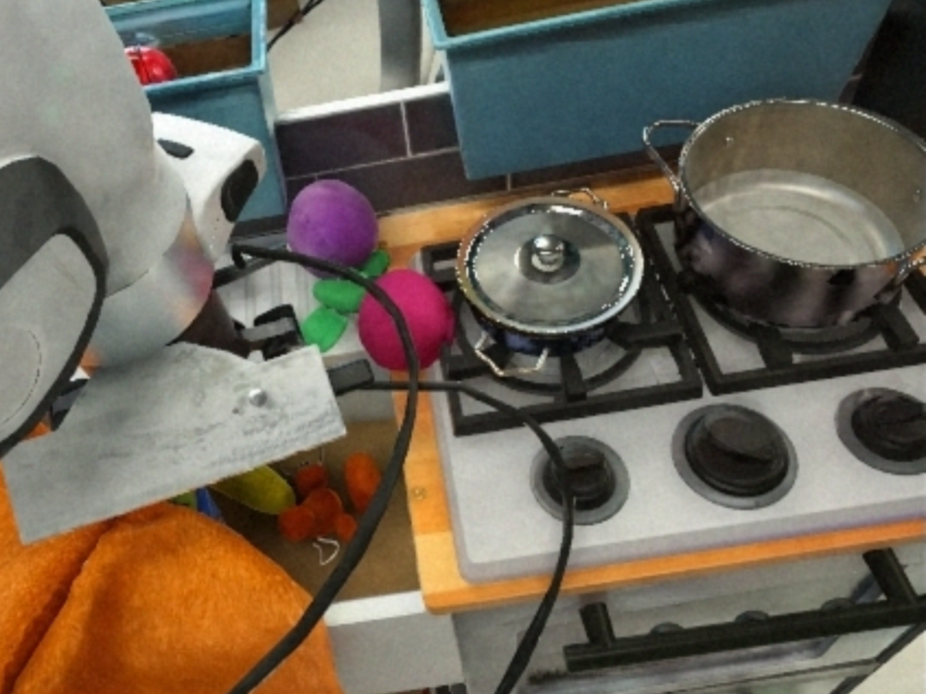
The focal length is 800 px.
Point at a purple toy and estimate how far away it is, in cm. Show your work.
Pixel: (353, 222)
Endpoints: (291, 208), (378, 234)
Span in pixels = sqrt((378 - 291)^2 + (234 - 208)^2) = 91 px
Actual span ≈ 5.9 cm
Depth = focal length * actual span / span in pixels = 800 * 5.9 / 91 = 51.9 cm
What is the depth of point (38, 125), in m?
0.23
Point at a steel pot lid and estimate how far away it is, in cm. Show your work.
Pixel: (546, 246)
Endpoints: (455, 263), (643, 263)
Span in pixels = 643 - 455 = 188 px
Actual span ≈ 10.1 cm
Depth = focal length * actual span / span in pixels = 800 * 10.1 / 188 = 43.0 cm
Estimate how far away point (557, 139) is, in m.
0.50
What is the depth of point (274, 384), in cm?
32.3
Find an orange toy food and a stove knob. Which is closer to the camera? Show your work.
Orange toy food: pixel (316, 519), depth ≈ 50.8 cm
Stove knob: pixel (732, 434), depth ≈ 39.9 cm
Depths: 39.9 < 50.8
Answer: stove knob
